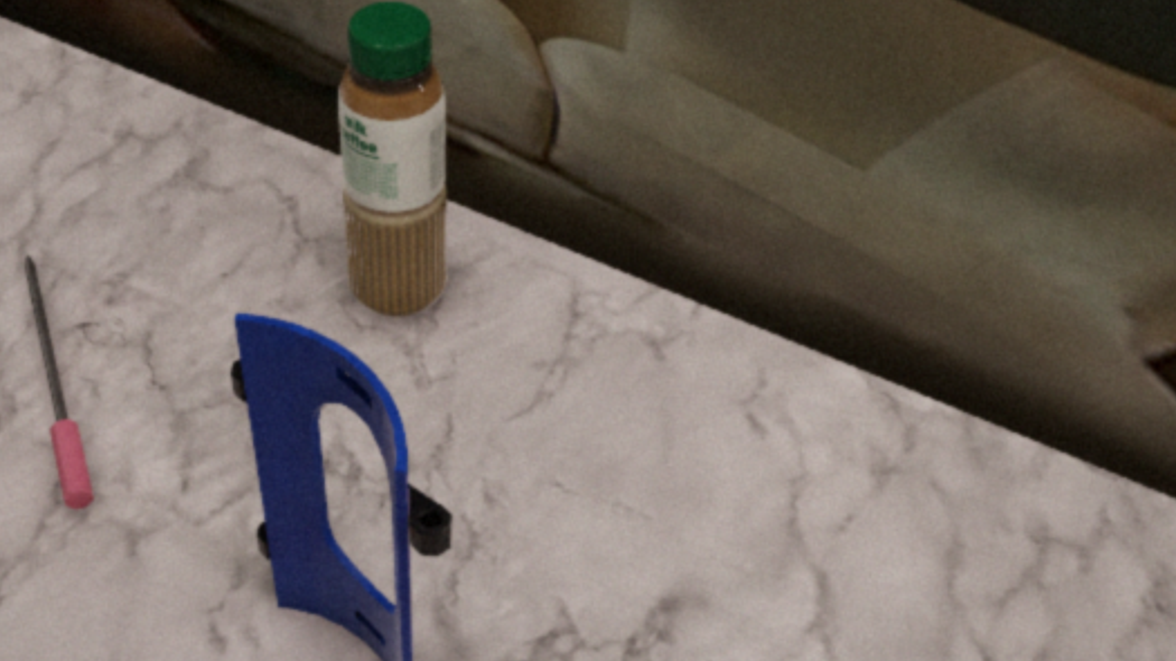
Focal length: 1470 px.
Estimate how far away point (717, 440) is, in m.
0.740
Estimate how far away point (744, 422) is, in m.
0.747
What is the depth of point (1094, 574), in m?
0.682
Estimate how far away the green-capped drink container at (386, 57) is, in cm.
73.5
